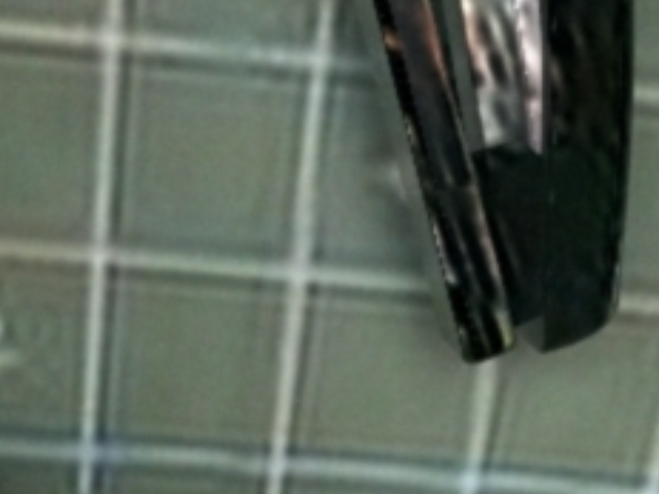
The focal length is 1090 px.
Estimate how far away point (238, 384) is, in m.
0.27
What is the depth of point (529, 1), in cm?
22.3
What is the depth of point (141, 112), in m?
0.25
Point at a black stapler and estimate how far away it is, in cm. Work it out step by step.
Location: (557, 75)
Endpoints: (377, 82), (635, 38)
Apparent span = √((635 − 377)² + (82 − 38)²) = 262 px
Physical span ≈ 5.3 cm
Depth = focal length × physical span / apparent span = 1090 × 5.3 / 262 = 22.0 cm
